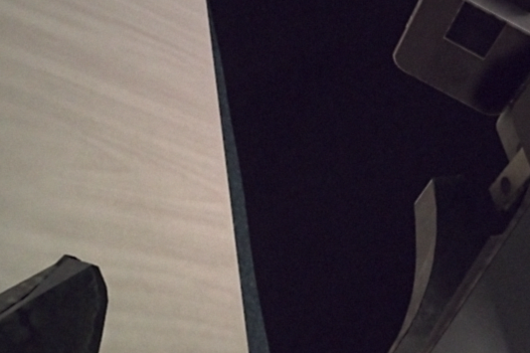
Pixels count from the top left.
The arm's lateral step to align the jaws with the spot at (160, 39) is 115 mm to the left.
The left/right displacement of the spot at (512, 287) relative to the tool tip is 31 mm to the right.
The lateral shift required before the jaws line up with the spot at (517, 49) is 45 mm to the right.
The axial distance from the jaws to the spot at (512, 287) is 19 mm.
